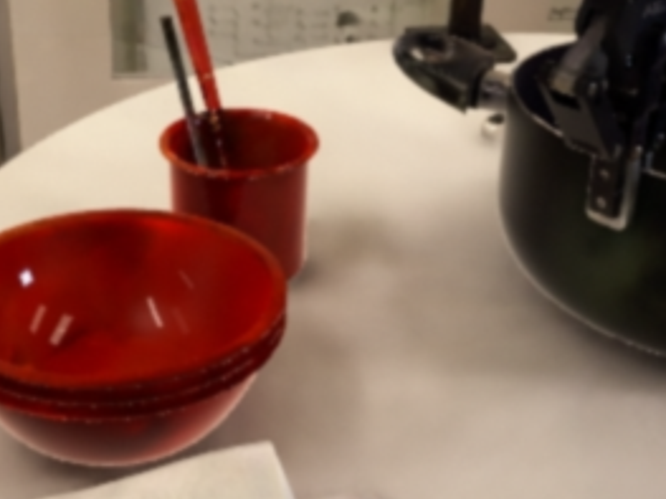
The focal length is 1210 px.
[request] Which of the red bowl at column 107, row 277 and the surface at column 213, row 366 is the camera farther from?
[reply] The red bowl at column 107, row 277.
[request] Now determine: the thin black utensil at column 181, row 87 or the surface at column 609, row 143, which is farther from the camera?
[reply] The thin black utensil at column 181, row 87.
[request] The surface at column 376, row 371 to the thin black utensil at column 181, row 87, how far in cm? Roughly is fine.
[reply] Approximately 20 centimeters.
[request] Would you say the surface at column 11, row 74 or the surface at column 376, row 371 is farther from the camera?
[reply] The surface at column 11, row 74.
